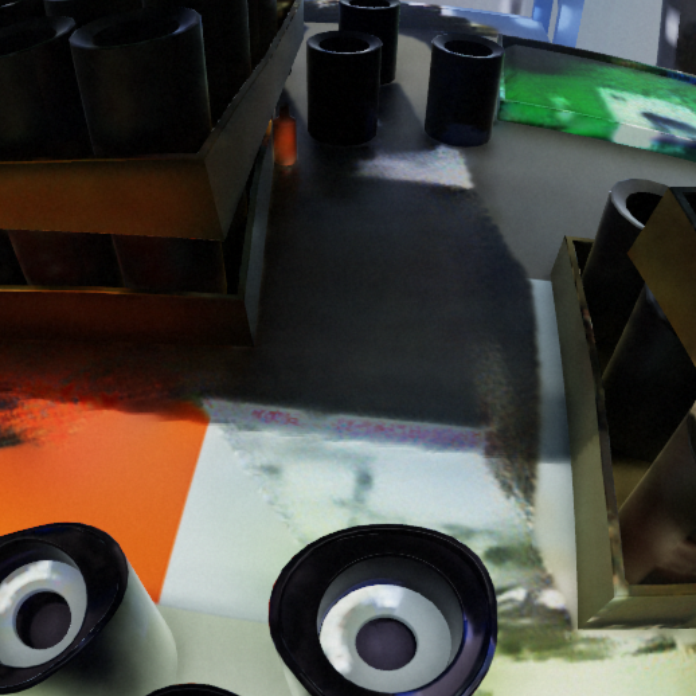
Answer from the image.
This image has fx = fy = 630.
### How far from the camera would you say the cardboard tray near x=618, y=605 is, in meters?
0.296 m

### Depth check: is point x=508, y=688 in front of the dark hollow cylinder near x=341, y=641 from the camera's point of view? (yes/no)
No

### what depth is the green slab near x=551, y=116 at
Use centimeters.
74.9 cm

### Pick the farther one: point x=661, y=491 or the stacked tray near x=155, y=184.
The stacked tray near x=155, y=184

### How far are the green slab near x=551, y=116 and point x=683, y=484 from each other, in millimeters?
596 mm

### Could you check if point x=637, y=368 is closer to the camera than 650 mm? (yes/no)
Yes

